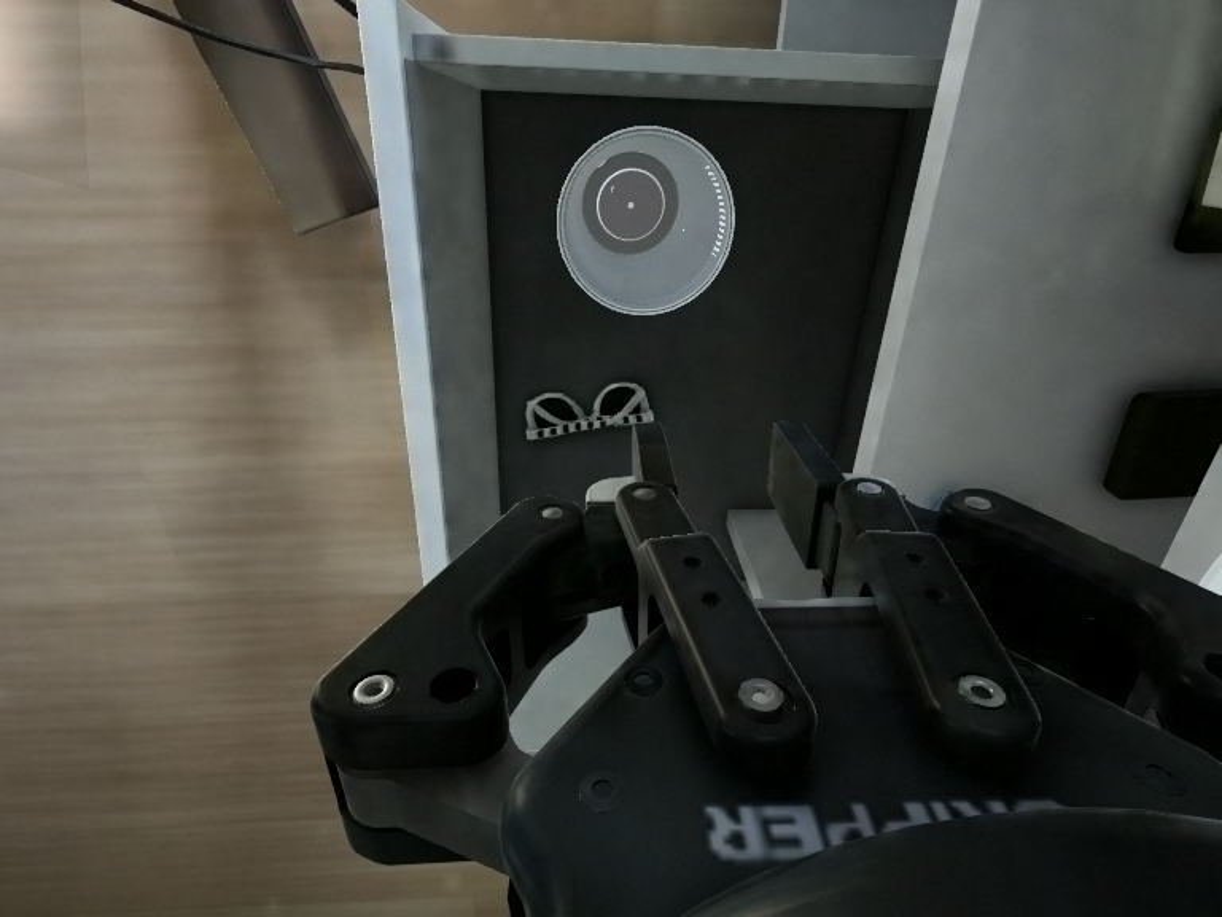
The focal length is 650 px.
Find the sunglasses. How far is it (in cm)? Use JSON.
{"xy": [556, 409], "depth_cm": 61.9}
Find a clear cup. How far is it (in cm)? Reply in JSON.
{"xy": [677, 222], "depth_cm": 54.6}
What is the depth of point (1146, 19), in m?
0.265
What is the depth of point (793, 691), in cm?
7.4
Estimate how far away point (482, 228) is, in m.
0.524
